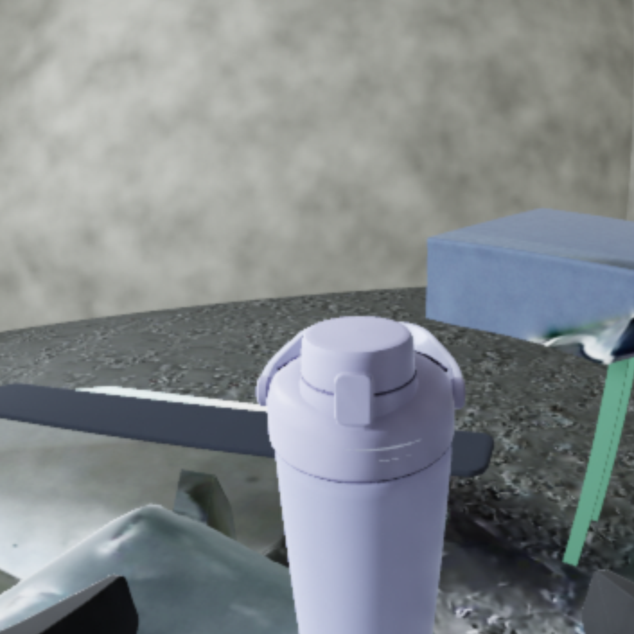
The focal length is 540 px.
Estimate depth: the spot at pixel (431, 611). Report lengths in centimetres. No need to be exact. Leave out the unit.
21
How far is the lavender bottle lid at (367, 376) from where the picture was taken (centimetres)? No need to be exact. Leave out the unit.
16
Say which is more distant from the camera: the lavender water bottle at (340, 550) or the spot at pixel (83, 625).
lavender water bottle at (340, 550)
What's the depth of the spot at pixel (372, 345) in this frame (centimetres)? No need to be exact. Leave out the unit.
16
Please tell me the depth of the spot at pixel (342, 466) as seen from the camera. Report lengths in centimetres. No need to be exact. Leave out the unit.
17
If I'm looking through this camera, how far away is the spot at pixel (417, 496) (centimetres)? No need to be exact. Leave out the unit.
17
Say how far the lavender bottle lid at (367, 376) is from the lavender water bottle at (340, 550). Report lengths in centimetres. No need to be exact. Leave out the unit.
7
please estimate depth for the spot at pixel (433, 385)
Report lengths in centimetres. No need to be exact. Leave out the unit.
18
